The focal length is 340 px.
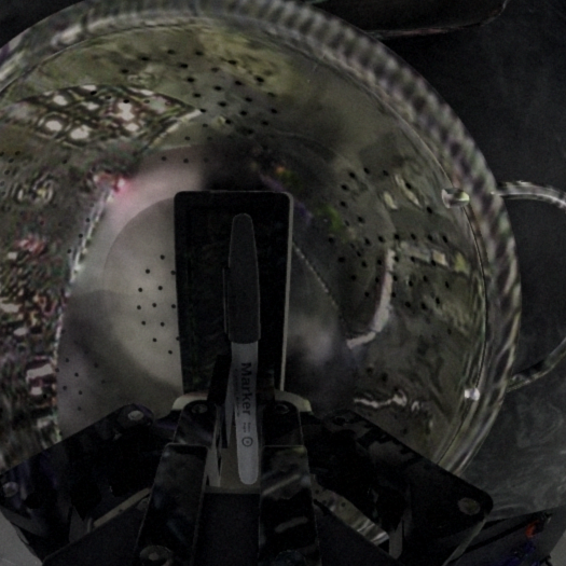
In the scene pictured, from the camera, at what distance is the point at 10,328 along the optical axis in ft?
0.47

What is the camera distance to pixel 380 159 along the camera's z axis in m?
0.11

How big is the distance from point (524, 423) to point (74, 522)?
350 millimetres

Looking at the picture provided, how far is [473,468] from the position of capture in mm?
264

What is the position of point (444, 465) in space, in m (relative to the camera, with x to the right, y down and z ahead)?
(0.065, 0.071, 0.112)

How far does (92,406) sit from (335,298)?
0.16 m

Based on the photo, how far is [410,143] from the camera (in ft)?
0.29

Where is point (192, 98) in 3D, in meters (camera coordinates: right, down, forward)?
(-0.036, -0.075, 0.122)

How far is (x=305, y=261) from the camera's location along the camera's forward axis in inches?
7.31

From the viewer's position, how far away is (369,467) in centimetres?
9.4

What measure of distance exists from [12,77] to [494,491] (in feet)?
1.56

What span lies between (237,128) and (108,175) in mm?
71

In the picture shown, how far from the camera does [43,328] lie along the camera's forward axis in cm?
16.4

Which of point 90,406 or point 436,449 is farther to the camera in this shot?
point 90,406

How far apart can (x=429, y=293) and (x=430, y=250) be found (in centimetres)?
2.0

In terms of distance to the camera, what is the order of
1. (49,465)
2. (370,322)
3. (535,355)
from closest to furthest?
(49,465)
(370,322)
(535,355)

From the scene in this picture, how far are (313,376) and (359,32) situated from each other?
17.4cm

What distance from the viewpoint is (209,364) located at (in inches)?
6.64

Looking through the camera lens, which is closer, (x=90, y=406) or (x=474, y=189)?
(x=474, y=189)

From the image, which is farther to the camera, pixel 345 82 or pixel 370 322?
pixel 370 322

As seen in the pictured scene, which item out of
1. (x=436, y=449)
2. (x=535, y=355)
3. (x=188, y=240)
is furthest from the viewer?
(x=535, y=355)

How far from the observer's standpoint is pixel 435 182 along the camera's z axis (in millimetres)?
94

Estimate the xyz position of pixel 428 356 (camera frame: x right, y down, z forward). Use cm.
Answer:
(6.3, 3.1, 13.8)
